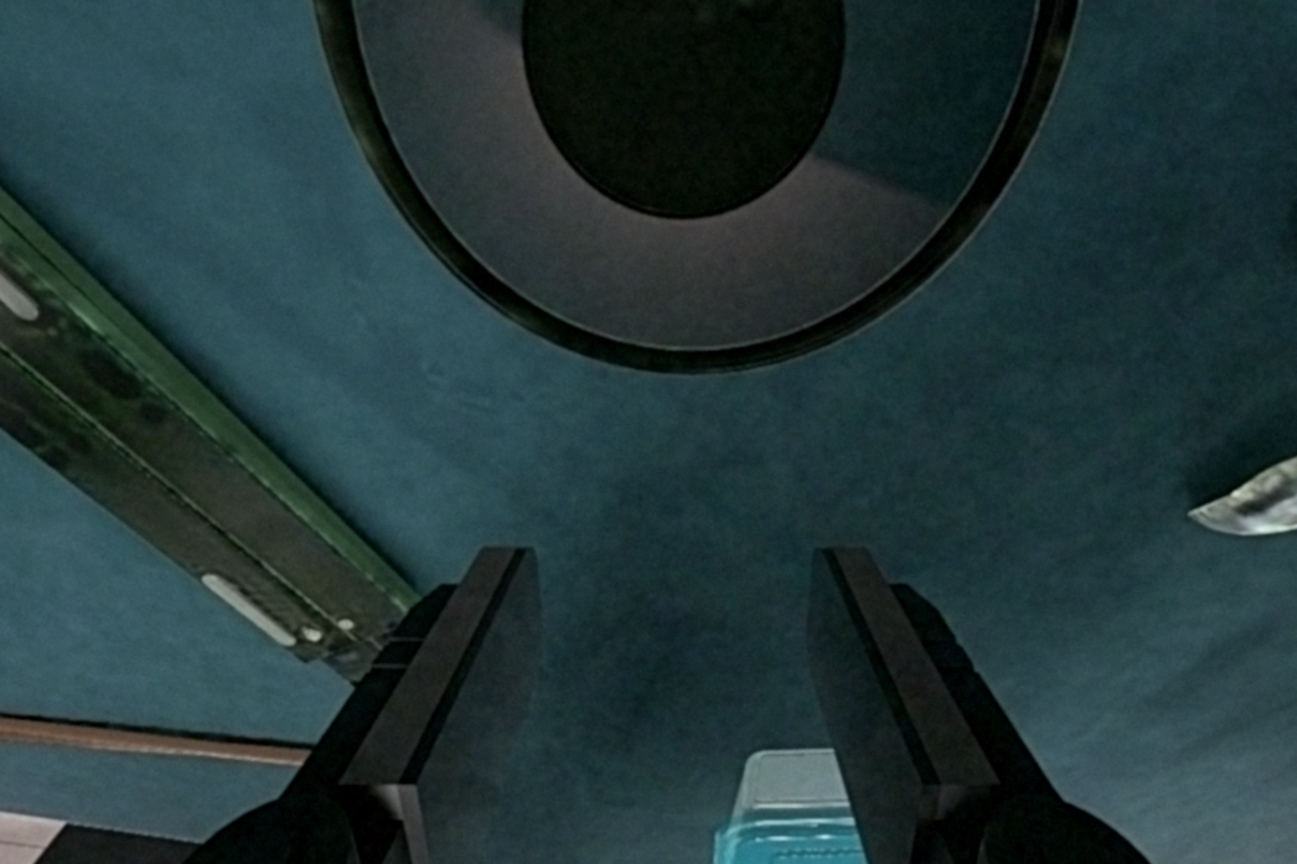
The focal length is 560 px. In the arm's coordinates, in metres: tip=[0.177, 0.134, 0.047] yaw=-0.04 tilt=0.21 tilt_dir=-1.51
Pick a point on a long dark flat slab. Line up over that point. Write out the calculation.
Long dark flat slab: pixel (33, 377)
Spot straight below the gripper: (671, 309)
Offset right in the picture ≈ -0.199 m
Offset up in the picture ≈ -0.015 m
Picture right, in the arm's axes = (cos(yaw), sin(yaw)) = (cos(-0.04), sin(-0.04)) = (0.999, -0.040)
Picture up, in the arm's axes = (-sin(yaw), cos(yaw)) = (0.040, 0.999)
Move = offset right · picture right + offset up · picture up = -0.199 · (0.999, -0.040) + (-0.015) · (0.040, 0.999) = (-0.199, -0.007) m
Target = tip + move = (0.177, 0.134) + (-0.199, -0.007) = (-0.022, 0.127) m
Length of the move = √((-0.199)² + (-0.007)²) = 0.199 m
Lined up before the move (within 0.02 m)? 0.199 ≥ 0.02, so no
